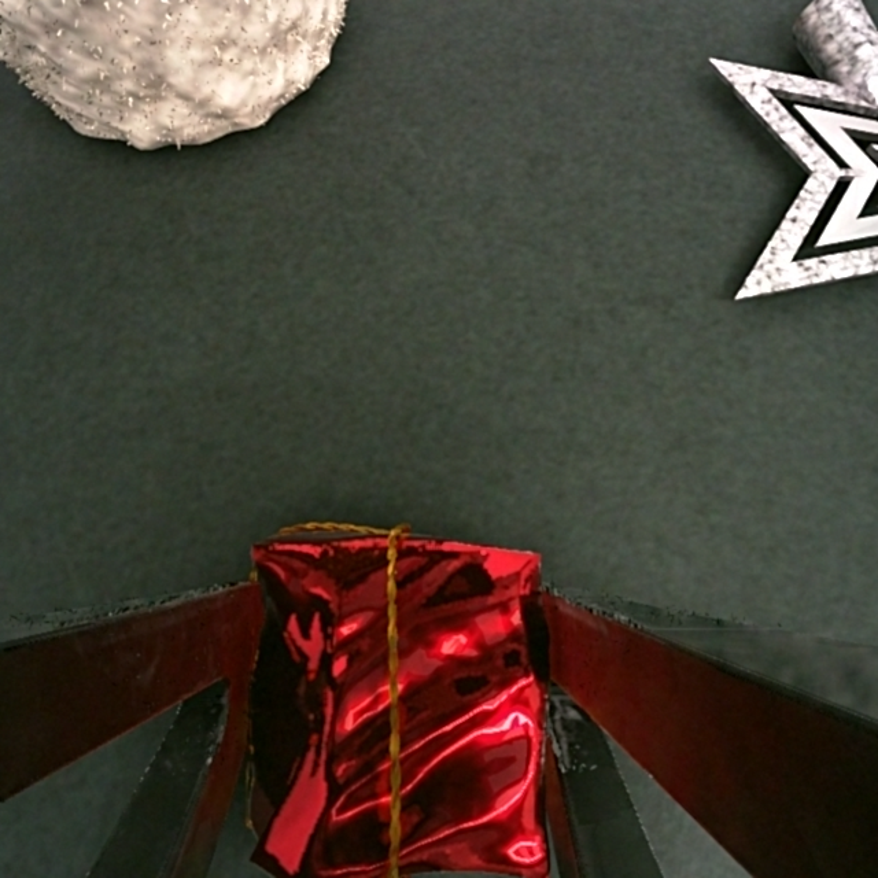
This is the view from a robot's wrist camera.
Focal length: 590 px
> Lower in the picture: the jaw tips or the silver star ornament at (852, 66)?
the jaw tips
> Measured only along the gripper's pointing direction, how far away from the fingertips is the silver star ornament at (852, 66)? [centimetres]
6.2 cm
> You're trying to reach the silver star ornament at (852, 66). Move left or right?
right
